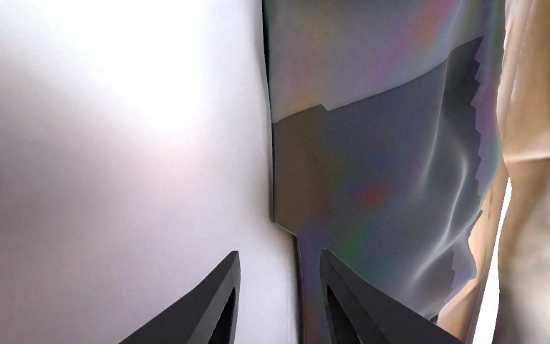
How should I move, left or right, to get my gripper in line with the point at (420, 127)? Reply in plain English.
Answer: Right, judging by the image.
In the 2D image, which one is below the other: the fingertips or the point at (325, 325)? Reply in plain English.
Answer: In the 2D image, the point at (325, 325) is below the fingertips.
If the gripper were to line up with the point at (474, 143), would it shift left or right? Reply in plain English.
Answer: The point at (474, 143)? right.
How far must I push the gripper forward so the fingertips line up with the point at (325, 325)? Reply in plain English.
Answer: Something like 83 mm.
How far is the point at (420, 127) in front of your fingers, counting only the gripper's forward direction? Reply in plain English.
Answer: That'd be 121 mm.
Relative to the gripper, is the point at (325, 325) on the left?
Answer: no
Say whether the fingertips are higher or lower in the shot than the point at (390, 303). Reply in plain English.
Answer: The fingertips are higher in the shot.
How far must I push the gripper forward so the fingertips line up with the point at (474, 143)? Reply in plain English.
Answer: 193 mm.
